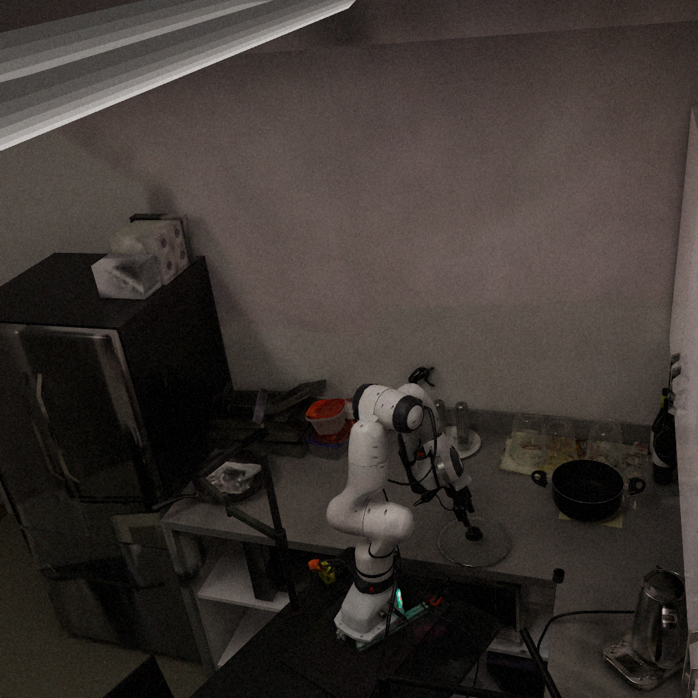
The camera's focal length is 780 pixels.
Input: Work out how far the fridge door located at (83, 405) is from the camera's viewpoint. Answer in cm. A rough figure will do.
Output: 284
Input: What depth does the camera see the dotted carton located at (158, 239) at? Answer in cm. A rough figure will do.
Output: 292
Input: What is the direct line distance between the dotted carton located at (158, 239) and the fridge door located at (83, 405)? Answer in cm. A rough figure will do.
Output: 67
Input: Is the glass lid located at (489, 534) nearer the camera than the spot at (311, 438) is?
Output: yes
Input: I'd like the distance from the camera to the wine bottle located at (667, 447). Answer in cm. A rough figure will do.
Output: 272
